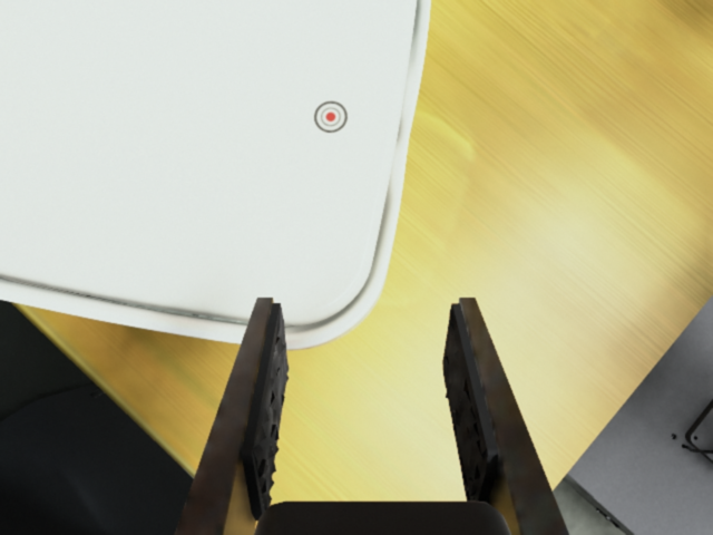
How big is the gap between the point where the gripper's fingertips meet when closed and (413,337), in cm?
39.5

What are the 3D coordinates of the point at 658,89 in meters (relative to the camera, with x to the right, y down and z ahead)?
(0.328, -0.193, 0.556)

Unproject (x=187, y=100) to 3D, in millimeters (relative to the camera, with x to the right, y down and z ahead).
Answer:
(-79, -78, 240)

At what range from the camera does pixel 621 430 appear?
2.998 ft

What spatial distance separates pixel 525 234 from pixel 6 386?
879mm

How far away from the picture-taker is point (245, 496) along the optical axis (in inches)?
3.81

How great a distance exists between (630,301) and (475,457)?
1.639 feet

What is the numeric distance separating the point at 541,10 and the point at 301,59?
438 mm

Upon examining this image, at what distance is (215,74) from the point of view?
0.242m

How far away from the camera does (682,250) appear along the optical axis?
1.760 ft

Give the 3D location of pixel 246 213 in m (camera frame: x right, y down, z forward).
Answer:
(-0.050, -0.025, 0.233)

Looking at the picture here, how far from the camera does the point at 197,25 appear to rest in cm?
24.4

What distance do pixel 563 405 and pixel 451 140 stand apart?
29.5 cm

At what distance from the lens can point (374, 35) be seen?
241 millimetres

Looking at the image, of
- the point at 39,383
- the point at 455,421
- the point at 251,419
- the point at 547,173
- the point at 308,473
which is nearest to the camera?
the point at 251,419

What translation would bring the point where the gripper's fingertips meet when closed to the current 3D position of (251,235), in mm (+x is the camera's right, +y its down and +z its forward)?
(-50, -33, 96)

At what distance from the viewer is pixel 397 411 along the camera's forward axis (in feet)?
1.688

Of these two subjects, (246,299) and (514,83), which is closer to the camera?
(246,299)

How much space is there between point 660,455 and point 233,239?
3.167 ft

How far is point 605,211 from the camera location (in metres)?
0.540

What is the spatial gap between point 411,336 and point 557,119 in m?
0.280

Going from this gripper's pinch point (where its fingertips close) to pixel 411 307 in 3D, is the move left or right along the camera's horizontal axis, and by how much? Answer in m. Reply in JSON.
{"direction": "right", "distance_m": 0.054}

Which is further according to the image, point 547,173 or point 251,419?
point 547,173

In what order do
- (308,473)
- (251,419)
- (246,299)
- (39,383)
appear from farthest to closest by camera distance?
(39,383) → (308,473) → (246,299) → (251,419)

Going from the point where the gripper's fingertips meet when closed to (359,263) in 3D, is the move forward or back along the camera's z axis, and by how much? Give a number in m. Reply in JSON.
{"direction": "forward", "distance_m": 0.094}

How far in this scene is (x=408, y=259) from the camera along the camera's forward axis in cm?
53.2
